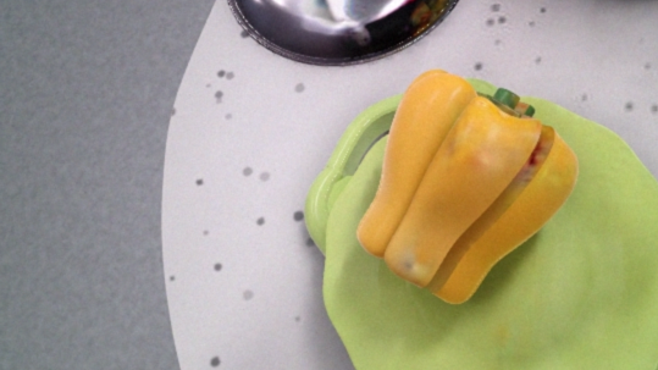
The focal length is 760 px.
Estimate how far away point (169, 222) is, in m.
0.24
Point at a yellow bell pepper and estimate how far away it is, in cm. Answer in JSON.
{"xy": [487, 139], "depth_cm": 17.0}
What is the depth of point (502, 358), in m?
0.20
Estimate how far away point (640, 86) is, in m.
0.24
